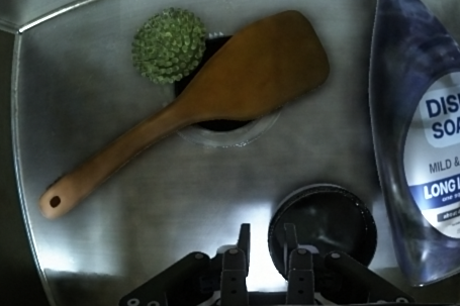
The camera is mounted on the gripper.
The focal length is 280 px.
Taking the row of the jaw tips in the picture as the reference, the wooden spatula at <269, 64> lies above it.
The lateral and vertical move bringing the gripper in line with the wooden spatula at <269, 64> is 0.002 m right and 0.124 m up.
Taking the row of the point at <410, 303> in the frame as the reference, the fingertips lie above it.
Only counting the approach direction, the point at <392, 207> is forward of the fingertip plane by 0.010 m.
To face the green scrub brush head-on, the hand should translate 0.070 m left and 0.147 m up.
